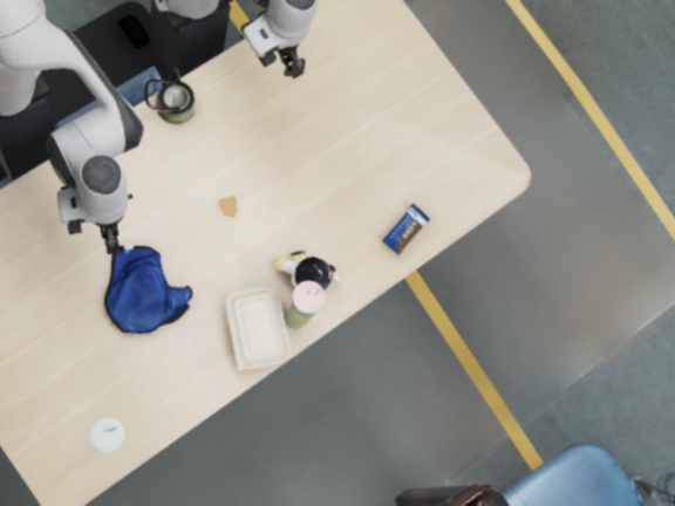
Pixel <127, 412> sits 2.42 meters from the camera.
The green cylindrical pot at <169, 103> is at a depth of 2.58 meters.
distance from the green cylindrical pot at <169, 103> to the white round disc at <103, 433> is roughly 0.78 meters
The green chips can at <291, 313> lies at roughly 2.41 meters from the camera.
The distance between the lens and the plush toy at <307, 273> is 2.42 meters.
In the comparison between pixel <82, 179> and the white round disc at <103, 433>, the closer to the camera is pixel <82, 179>.
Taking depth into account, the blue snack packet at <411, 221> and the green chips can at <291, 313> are 0.39 meters apart.
